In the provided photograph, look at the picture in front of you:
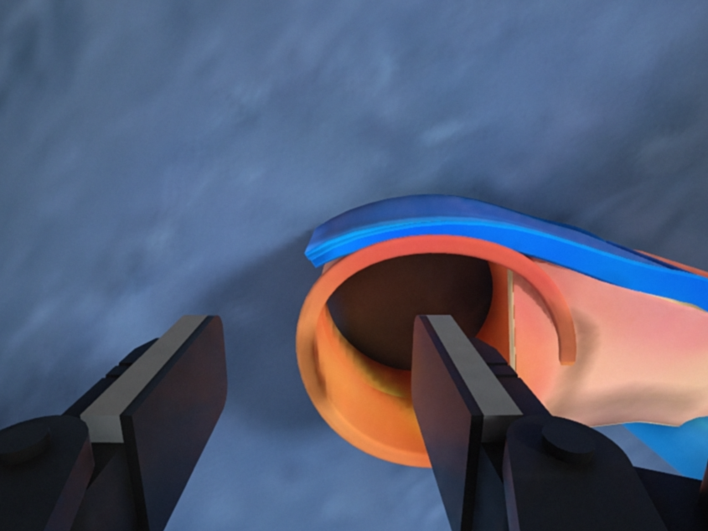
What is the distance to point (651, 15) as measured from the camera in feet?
0.474

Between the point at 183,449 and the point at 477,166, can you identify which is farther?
the point at 477,166

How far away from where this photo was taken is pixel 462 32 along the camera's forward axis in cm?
14.3

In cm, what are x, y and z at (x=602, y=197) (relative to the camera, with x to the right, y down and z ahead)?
(9.6, -2.6, 16.1)

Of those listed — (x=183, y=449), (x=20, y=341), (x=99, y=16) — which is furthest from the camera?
(x=20, y=341)

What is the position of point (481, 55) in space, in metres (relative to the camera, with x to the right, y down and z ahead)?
(0.045, -0.074, 0.145)

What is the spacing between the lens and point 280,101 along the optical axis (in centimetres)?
14.7

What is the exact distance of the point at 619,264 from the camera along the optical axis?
104 millimetres

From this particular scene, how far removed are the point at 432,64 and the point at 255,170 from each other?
0.244 feet

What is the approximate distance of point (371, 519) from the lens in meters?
0.193

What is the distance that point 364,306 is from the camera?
16.7 centimetres

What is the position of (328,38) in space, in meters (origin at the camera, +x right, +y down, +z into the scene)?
(-0.009, -0.080, 0.143)

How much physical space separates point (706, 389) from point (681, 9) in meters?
0.127

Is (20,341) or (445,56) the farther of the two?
(20,341)

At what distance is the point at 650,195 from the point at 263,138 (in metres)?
0.150

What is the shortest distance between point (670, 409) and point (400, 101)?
128mm

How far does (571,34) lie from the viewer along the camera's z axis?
145 millimetres

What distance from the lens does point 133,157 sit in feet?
0.492

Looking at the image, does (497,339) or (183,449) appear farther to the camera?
(497,339)

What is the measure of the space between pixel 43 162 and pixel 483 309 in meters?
0.180

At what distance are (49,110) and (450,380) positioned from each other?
168mm

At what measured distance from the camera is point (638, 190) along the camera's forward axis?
0.161m

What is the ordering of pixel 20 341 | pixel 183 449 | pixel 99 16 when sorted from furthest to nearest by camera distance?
pixel 20 341 → pixel 99 16 → pixel 183 449
